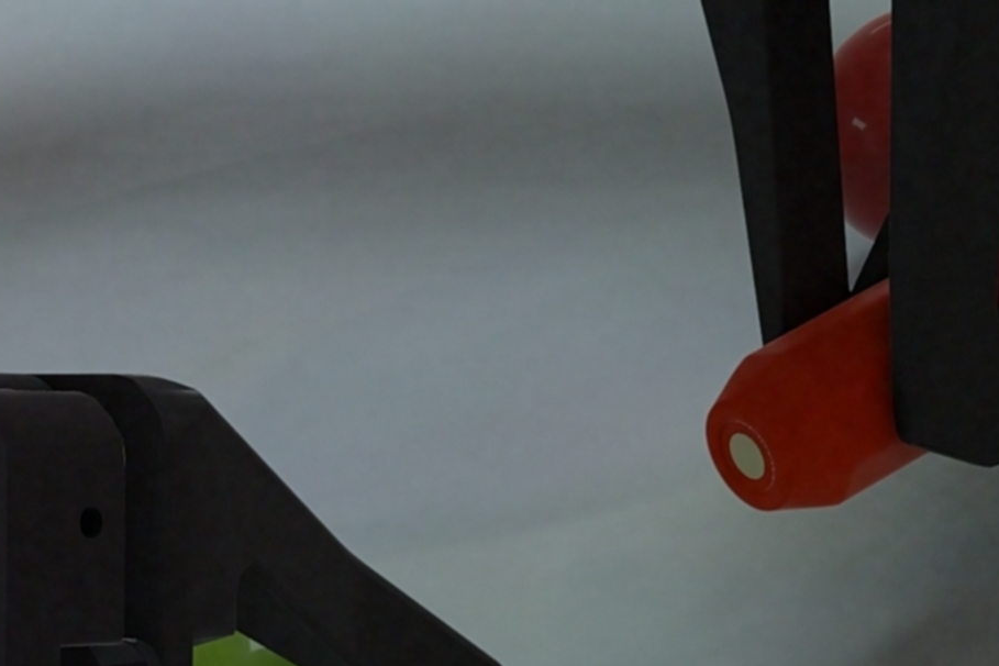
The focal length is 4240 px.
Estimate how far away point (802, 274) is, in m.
0.463
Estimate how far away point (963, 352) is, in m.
0.447
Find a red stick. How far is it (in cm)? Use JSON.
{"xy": [822, 446], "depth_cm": 44.5}
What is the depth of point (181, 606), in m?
0.342
